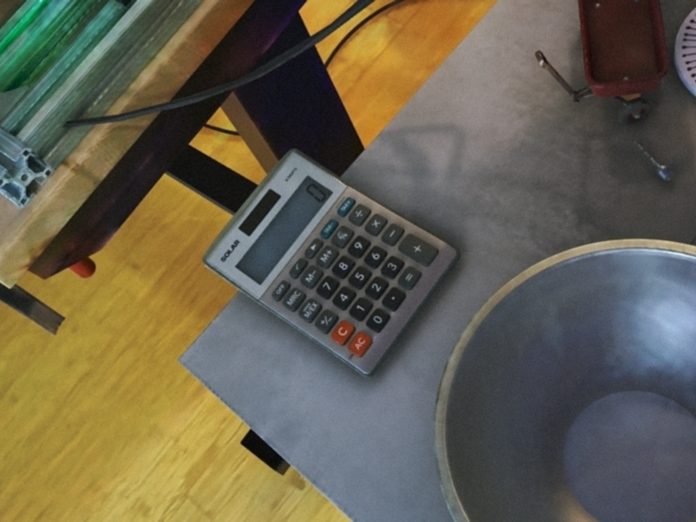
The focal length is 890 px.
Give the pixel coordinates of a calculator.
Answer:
(285, 235)

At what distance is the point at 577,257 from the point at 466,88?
20.6cm

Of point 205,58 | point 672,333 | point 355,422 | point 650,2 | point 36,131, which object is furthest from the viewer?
point 205,58

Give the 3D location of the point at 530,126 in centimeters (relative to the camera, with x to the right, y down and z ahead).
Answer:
(12.4, -9.1, 60.3)

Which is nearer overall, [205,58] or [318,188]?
[318,188]

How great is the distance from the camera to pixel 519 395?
504mm

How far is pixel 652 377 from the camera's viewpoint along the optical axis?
1.653 ft

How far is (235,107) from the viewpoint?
2.745 feet

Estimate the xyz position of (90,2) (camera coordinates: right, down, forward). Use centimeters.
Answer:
(-21.3, -21.5, 73.5)

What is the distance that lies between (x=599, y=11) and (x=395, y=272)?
0.225 m

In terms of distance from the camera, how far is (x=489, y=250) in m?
0.572

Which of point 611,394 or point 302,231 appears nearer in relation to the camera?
point 611,394

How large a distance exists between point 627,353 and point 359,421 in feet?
0.538

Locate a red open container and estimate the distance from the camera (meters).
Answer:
(619, 31), 0.585 meters

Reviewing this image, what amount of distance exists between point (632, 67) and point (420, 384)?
0.245m

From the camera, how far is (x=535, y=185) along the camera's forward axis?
1.912ft

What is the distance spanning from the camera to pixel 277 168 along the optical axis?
0.614m

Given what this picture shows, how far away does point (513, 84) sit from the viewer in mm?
623

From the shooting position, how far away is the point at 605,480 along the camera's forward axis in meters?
0.489
